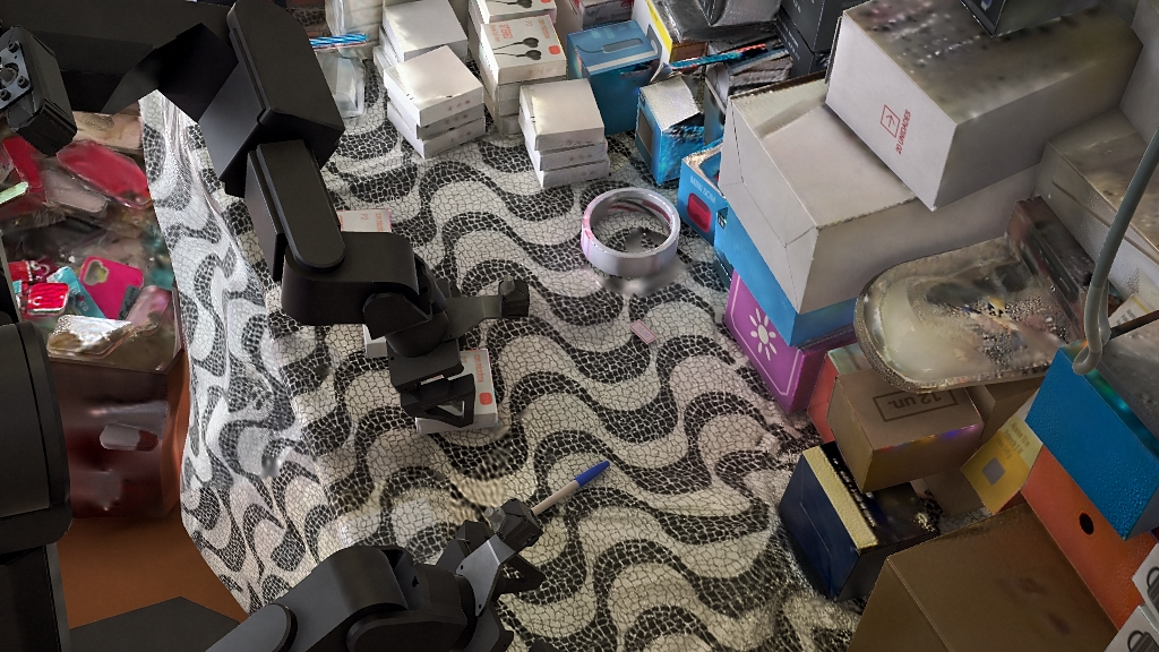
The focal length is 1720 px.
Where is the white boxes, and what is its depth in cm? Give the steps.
Pixel: (567, 110)
Endpoints: (525, 118), (598, 109)
Span in the image = √((598 − 525)² + (118 − 109)²) = 74 px
Real span ≈ 7.6 cm
Distance = focal length × real span / span in the image = 1720 × 7.6 / 74 = 176.6 cm
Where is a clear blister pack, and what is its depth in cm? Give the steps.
Pixel: (980, 315)
Endpoints: (860, 347), (1051, 298)
Span in the image = √((1051 − 860)² + (347 − 298)²) = 197 px
Real span ≈ 17.0 cm
Distance = focal length × real span / span in the image = 1720 × 17.0 / 197 = 148.4 cm
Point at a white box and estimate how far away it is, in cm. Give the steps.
Pixel: (932, 128)
Endpoints: (828, 105), (1119, 105)
Span in the image = 1119 − 828 = 291 px
Real span ≈ 24.1 cm
Distance = focal length × real span / span in the image = 1720 × 24.1 / 291 = 142.4 cm
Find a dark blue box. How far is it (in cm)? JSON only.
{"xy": [842, 520], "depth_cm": 143.7}
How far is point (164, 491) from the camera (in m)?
2.527
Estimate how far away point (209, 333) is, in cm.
218.0
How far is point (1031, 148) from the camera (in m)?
1.412
